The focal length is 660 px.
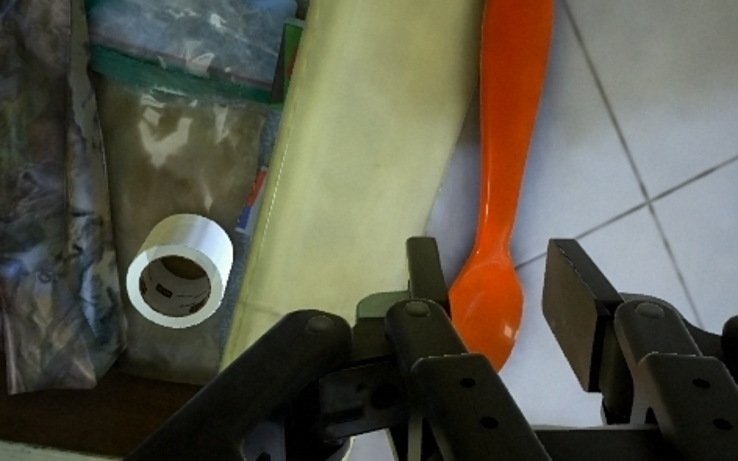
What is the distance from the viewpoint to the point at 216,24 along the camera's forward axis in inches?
15.30

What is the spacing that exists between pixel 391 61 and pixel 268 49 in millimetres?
210

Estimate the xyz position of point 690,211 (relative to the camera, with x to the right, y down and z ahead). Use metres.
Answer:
(0.119, -0.007, 0.241)

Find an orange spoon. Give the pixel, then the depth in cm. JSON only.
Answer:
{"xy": [515, 25], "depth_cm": 20.2}

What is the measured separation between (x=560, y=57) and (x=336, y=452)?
0.503 ft

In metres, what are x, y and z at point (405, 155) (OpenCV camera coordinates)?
(0.013, -0.026, 0.224)

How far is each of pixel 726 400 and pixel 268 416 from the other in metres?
0.066

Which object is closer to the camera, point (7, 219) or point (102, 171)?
point (7, 219)

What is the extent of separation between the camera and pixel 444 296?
0.135m

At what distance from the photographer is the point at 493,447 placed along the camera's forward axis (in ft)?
0.273

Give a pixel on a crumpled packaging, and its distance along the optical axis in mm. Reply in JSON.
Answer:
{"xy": [52, 139], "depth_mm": 392}

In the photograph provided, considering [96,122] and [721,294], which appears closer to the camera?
[721,294]

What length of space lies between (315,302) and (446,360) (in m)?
0.145

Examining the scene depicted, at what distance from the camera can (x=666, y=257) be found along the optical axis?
249 millimetres

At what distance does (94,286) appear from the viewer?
0.429m

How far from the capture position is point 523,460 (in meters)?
0.081

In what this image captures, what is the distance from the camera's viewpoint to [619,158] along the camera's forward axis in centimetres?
23.2

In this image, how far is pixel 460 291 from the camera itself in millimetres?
240

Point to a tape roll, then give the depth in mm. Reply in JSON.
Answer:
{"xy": [166, 302], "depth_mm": 423}

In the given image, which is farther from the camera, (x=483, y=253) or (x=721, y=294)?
(x=721, y=294)
